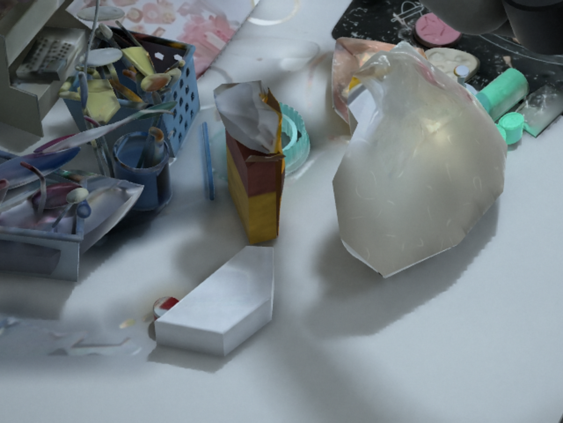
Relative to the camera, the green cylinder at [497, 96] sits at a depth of 2.02 m.
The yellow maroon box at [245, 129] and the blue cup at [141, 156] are 0.16 m apart.
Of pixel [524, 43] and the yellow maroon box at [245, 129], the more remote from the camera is the yellow maroon box at [245, 129].
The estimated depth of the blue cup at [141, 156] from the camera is 1.94 m.
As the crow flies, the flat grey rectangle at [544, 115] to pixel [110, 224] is 0.50 m.
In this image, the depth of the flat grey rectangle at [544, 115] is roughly 2.05 m.
